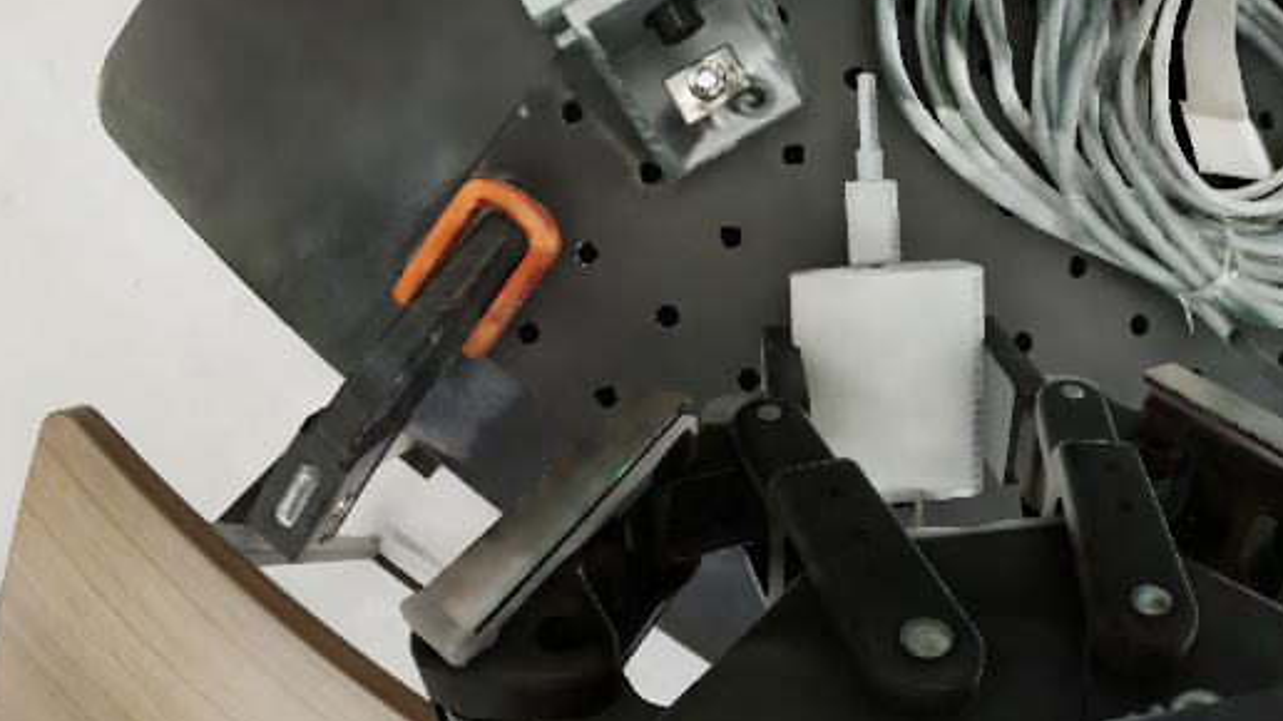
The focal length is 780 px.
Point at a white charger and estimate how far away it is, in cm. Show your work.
Location: (913, 443)
Opposite edges: (790, 300), (982, 300)
Span in pixels = 982 − 790 = 192 px
Real span ≈ 3.8 cm
Depth = focal length × real span / span in pixels = 780 × 3.8 / 192 = 15.4 cm
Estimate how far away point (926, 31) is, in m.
0.177
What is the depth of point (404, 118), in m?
0.198
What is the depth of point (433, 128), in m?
0.199
